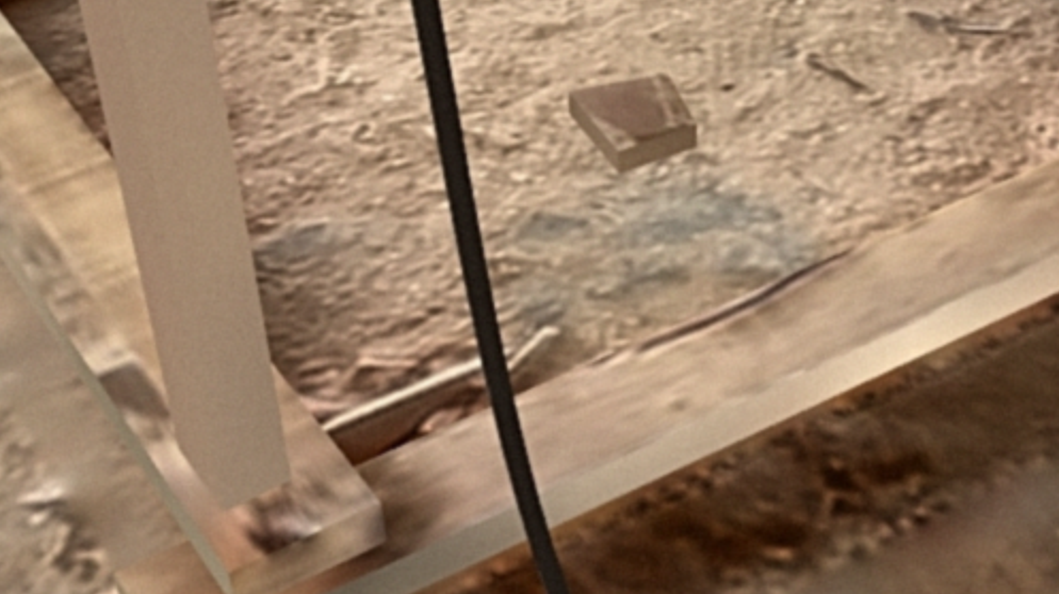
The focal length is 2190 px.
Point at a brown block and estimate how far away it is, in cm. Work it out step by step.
Location: (614, 120)
Opposite edges: (586, 135), (683, 103)
Size in pixels = sqrt((683 - 586)**2 + (135 - 103)**2) = 102 px
Actual size ~ 4.7 cm
Distance from the camera = focal length * actual size / size in pixels = 2190 * 4.7 / 102 = 100.9 cm
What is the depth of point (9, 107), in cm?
99.2
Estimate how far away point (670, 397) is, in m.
0.853
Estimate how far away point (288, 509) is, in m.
0.787
